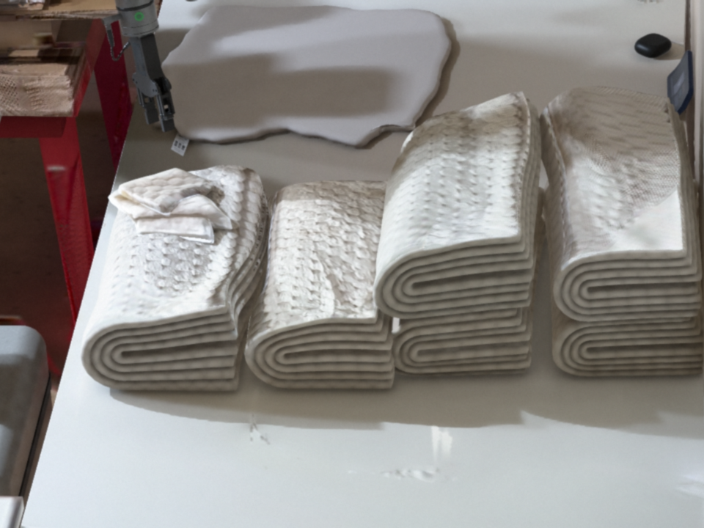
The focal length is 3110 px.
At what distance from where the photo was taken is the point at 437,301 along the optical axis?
4358 mm

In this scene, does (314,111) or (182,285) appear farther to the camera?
(314,111)

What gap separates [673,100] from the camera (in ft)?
16.611

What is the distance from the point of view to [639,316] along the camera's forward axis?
4.347 m

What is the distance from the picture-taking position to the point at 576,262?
4.298 meters

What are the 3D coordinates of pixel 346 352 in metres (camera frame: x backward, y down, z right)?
(-4.377, 0.124, -0.008)

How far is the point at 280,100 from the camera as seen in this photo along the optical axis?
5.107m

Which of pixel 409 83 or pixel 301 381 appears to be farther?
pixel 409 83

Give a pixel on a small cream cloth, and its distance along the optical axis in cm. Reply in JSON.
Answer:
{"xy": [165, 207], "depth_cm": 458.6}

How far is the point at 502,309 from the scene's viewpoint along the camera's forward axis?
14.344 ft

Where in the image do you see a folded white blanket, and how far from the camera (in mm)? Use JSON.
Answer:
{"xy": [611, 221], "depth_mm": 4373}

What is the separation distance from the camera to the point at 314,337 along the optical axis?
4.351 metres

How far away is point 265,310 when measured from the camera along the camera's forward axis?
4.415 meters

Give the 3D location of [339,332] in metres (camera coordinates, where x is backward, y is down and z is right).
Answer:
(-4.354, 0.096, -0.017)

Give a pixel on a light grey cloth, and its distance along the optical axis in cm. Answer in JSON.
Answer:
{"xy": [305, 77], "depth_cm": 517.0}

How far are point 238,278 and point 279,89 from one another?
2.427ft

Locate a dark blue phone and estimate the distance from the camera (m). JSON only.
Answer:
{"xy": [680, 75], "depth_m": 5.092}

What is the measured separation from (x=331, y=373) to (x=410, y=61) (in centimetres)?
95.7

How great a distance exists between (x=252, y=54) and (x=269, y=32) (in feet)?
0.268

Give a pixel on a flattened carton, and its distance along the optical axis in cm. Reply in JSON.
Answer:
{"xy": [88, 16], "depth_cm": 544.0}

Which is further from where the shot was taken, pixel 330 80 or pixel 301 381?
pixel 330 80

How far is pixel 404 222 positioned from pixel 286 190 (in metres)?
0.321
